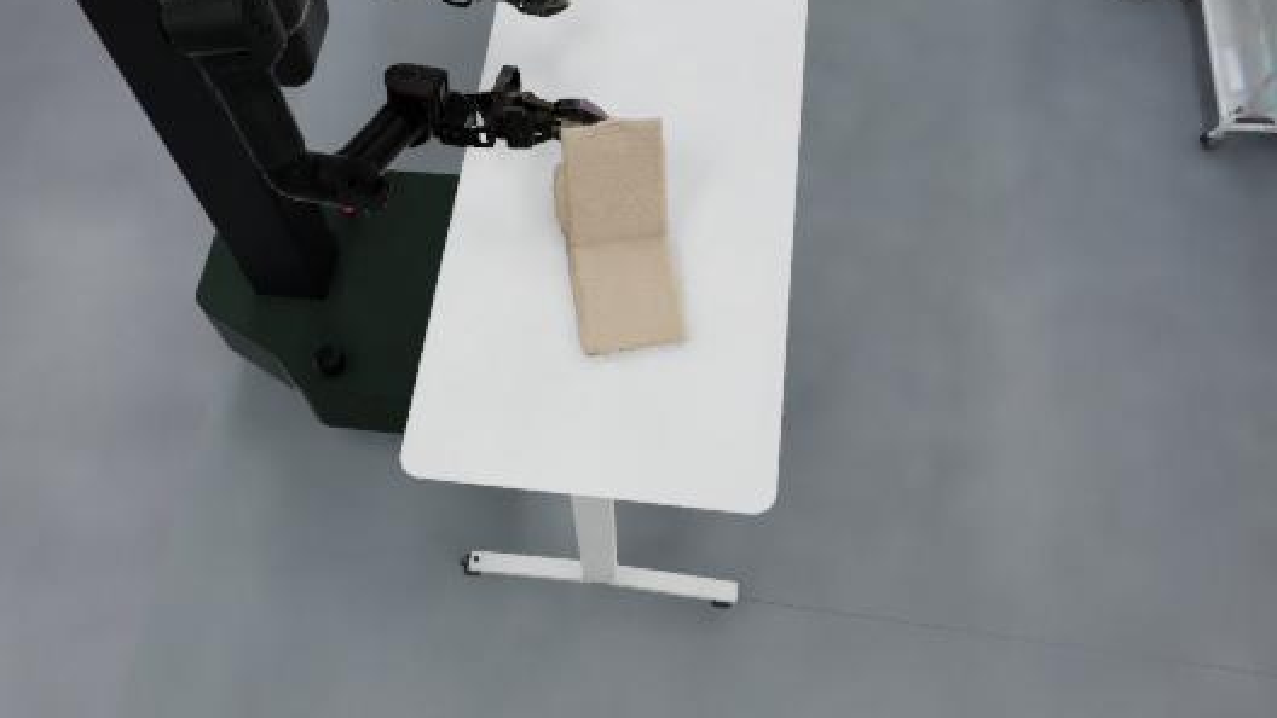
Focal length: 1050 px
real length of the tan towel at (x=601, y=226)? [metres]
In the real world, the longest dimension of the tan towel at (x=601, y=226) is about 0.38 metres.
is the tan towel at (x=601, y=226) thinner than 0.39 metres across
yes
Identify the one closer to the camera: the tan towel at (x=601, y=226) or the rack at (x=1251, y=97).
Between the tan towel at (x=601, y=226) and the rack at (x=1251, y=97), the one closer to the camera is the tan towel.
